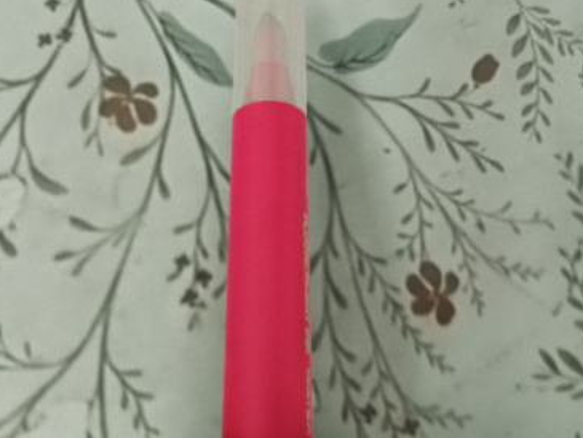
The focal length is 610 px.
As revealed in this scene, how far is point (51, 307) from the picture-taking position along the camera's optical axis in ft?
0.462

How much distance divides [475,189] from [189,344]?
0.083 m

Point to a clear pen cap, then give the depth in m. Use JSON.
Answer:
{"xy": [259, 5], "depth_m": 0.124}

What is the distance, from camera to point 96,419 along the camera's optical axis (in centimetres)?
13.7

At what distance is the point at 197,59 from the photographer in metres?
0.159

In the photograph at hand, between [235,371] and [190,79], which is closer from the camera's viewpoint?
[235,371]

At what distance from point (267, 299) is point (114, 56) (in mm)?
88

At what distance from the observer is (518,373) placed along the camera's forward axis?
0.151 metres

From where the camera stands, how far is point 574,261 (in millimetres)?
159

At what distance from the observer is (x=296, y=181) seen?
0.368 feet

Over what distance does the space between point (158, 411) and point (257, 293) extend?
5.3 cm

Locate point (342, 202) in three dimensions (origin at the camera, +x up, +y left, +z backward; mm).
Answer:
(4, -13, -155)

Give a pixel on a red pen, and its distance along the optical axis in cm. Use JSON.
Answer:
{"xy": [277, 371], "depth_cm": 9.9}

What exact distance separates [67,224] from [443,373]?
0.097 metres

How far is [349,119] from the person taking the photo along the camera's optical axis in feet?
0.527

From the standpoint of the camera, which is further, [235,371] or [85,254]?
[85,254]

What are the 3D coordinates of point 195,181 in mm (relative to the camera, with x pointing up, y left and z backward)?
(9, 24, -152)

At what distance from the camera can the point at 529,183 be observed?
16.3cm

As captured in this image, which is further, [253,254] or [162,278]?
[162,278]
